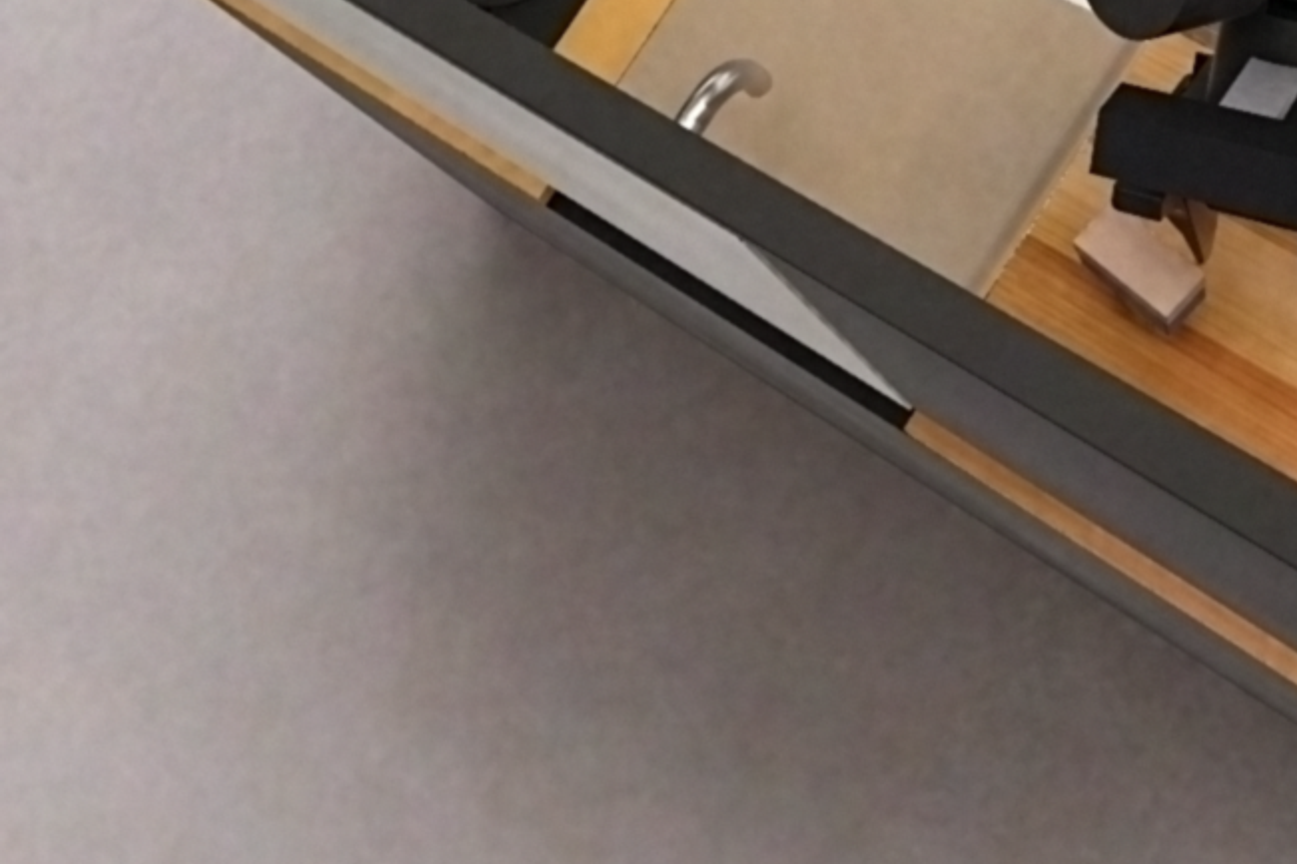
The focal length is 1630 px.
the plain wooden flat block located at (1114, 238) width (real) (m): 0.03
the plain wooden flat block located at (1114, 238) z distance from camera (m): 0.78
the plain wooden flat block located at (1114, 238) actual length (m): 0.06
